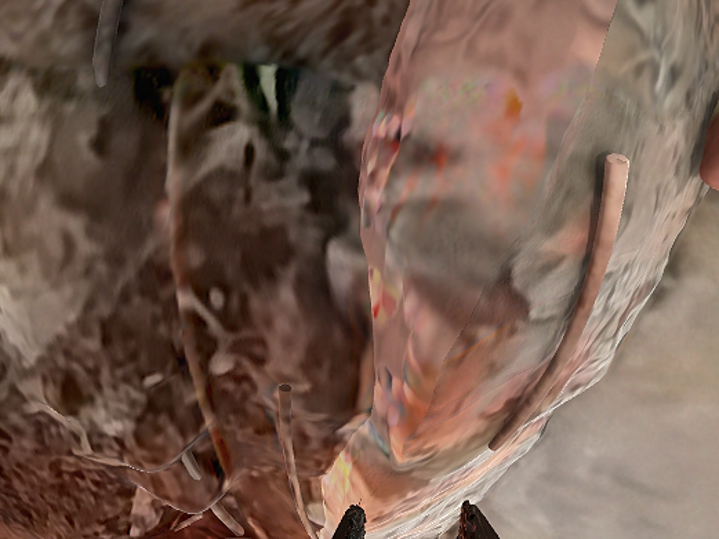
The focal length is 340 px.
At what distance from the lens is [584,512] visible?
0.586ft

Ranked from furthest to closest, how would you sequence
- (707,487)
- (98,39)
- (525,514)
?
(525,514), (707,487), (98,39)

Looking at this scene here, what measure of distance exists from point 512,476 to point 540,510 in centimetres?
4.4

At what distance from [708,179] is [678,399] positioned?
0.448ft

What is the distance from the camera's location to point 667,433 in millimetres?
137

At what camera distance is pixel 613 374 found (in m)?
0.180

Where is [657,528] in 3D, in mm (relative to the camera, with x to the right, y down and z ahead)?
(203, 184, 121)

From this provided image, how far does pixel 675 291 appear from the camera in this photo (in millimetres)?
143

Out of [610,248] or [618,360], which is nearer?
[610,248]

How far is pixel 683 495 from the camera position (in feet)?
0.370

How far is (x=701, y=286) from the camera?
0.416 feet

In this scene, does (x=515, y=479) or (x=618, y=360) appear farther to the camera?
(x=515, y=479)

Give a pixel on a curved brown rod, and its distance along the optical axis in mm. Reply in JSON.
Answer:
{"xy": [587, 303], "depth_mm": 97}

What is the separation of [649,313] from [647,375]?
4.2 cm

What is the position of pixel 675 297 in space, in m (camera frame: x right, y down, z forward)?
(0.190, 0.016, 0.143)

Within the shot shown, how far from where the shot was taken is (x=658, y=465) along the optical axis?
0.136m

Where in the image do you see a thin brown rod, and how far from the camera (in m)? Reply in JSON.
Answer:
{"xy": [286, 423], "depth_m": 0.148}

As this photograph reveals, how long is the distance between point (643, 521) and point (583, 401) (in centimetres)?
11.3

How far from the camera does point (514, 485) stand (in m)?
0.244
